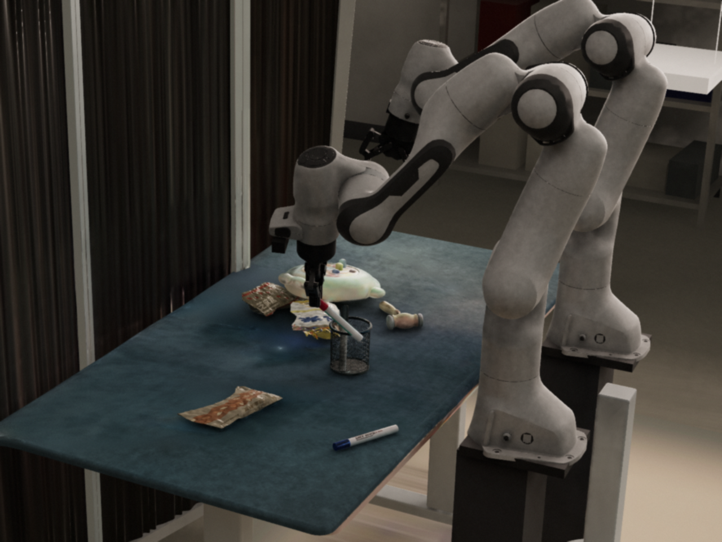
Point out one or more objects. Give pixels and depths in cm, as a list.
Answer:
- beige toy (416, 319): 320.1 cm
- black mesh pen holder (360, 365): 297.4 cm

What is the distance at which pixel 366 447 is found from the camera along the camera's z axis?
8.834 ft

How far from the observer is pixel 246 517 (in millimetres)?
2652

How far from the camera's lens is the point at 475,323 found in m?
3.25

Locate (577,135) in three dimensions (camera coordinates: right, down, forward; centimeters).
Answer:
(36.8, -23.0, 245.3)

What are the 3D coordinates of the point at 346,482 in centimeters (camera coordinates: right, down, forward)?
(-2.6, 37.7, 257.2)

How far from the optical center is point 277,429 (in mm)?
2751

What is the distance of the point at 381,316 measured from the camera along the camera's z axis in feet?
10.73

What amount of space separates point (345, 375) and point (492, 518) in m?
0.46

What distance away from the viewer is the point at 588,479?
3180 mm

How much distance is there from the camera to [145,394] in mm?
2872

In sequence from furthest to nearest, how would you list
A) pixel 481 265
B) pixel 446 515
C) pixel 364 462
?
pixel 446 515
pixel 481 265
pixel 364 462

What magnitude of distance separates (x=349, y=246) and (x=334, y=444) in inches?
42.28

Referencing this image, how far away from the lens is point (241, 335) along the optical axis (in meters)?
3.15

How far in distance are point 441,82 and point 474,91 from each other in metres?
0.54

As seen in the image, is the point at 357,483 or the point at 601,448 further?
the point at 601,448

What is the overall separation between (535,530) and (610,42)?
3.159 ft

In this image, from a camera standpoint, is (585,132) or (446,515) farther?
(446,515)
